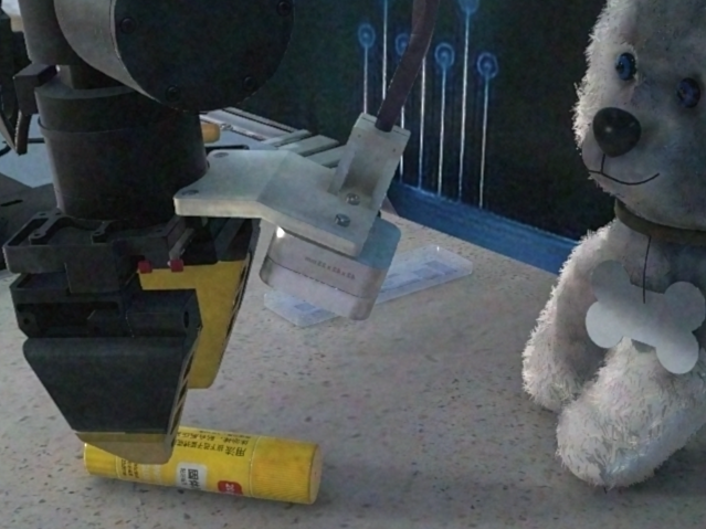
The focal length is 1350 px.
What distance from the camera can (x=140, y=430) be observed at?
47.9cm

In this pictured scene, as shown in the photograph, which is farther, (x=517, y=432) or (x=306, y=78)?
(x=306, y=78)

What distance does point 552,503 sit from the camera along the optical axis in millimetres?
563

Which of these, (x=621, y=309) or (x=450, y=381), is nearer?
(x=621, y=309)

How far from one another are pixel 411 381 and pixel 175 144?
0.227 meters

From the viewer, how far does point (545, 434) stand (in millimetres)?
614

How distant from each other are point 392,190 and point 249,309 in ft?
0.870

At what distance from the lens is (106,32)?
1.258 ft

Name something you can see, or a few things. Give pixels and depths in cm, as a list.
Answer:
- clear plastic box [420,266]: 76.7 cm
- yellow cylinder [291,475]: 54.4 cm

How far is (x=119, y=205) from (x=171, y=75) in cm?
9.6

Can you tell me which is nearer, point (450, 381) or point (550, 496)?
point (550, 496)

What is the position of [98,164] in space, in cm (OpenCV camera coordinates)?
(-8.8, -3.5, 46.7)

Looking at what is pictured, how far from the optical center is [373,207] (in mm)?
488

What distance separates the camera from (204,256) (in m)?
0.485

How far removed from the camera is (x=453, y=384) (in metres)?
0.655

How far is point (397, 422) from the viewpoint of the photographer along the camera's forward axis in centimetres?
62.1

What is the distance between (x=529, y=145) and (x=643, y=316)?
1.142ft

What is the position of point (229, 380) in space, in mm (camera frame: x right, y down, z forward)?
(-60, 56, 655)
